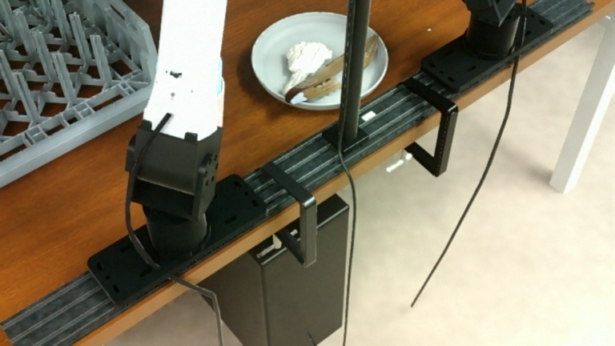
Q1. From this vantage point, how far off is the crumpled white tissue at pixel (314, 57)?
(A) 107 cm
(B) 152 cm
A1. (A) 107 cm

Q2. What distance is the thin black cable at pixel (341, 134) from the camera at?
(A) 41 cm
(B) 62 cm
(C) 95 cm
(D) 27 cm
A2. (C) 95 cm

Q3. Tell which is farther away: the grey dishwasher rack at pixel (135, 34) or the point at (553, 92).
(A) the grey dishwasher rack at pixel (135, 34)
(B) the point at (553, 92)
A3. (B) the point at (553, 92)

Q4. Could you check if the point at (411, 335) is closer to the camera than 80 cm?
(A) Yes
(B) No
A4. (B) No

